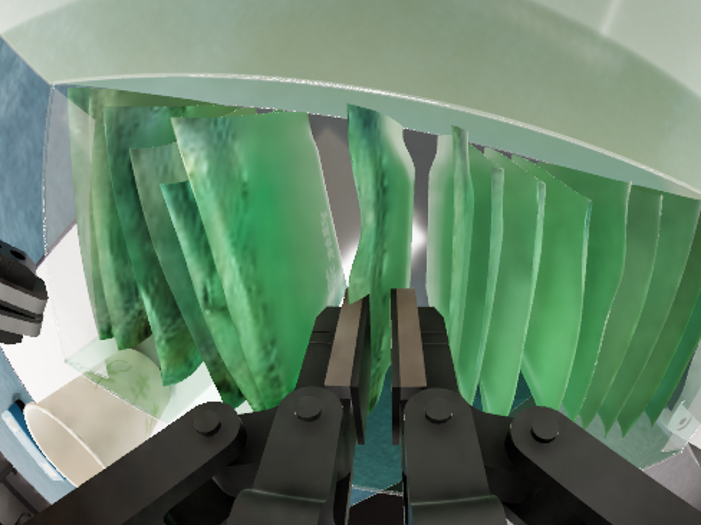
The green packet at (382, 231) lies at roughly 9 centimeters from the camera.
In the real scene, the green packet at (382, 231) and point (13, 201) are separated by 30 centimeters, point to point.
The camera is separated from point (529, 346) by 12 centimeters.
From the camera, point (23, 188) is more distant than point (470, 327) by 8 centimeters.
